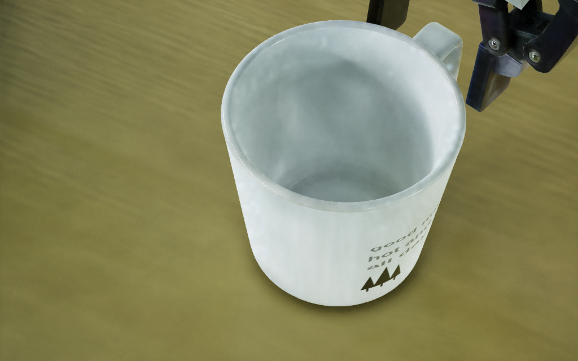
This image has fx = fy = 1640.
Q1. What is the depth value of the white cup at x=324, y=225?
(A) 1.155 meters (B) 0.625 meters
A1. B

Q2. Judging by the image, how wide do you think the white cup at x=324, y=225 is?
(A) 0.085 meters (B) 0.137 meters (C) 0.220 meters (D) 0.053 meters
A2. A

